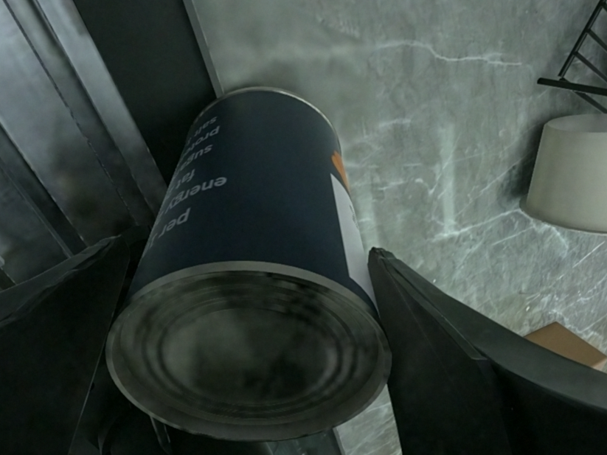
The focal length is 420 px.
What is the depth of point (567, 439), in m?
0.055
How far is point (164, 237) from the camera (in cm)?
11.5
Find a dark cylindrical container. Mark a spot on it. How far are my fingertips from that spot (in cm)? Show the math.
Where the fingertips would meet: at (244, 234), depth ≈ 13.9 cm
Dark cylindrical container: at (263, 274), depth ≈ 9.2 cm
Forward = object depth − fingertip depth = 9.2 − 13.9 = -4.7 cm
Right of the fingertips ≈ 0.7 cm
Down from the fingertips ≈ 0.2 cm
Distance = √(forward² + right² + down²) = √((-4.7)² + 0.7² + 0.2²) = 4.8 cm
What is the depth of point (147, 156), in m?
0.177
